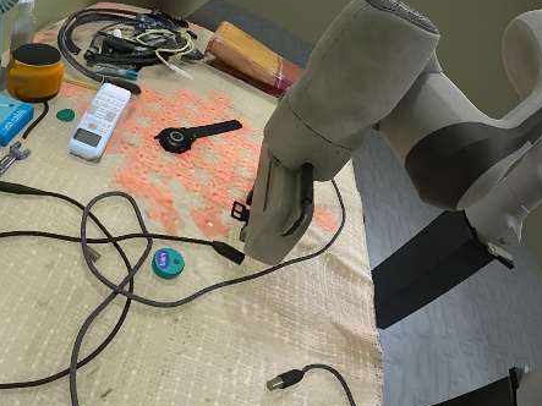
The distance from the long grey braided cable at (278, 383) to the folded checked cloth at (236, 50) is 62.9 centimetres.
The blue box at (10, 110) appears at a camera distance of 32.7 centimetres.
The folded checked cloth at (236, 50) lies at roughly 68.7 centimetres from the camera.
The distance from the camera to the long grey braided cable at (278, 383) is 29.7 centimetres.
